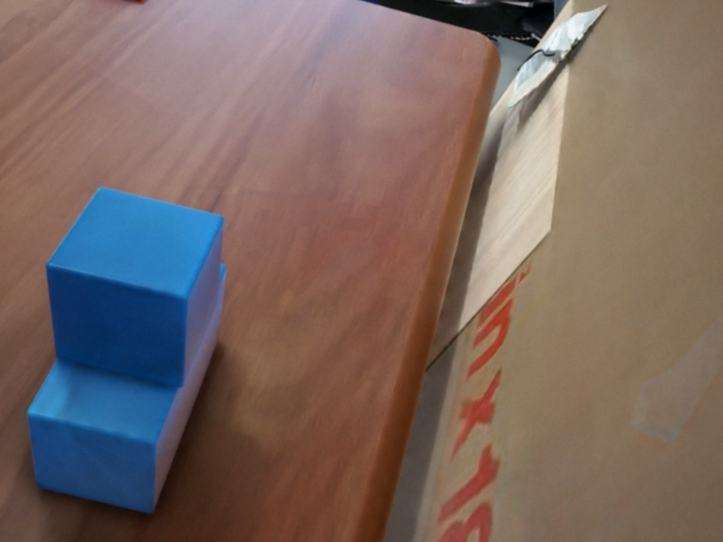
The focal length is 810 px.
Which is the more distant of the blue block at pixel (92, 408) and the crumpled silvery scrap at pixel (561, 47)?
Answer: The crumpled silvery scrap
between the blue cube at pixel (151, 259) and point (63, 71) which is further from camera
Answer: Point (63, 71)
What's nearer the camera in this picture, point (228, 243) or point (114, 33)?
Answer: Point (228, 243)
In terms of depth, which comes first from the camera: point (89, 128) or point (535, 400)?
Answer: Point (535, 400)
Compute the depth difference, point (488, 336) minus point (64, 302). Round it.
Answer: About 4 in
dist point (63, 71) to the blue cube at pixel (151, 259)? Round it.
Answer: About 8 in
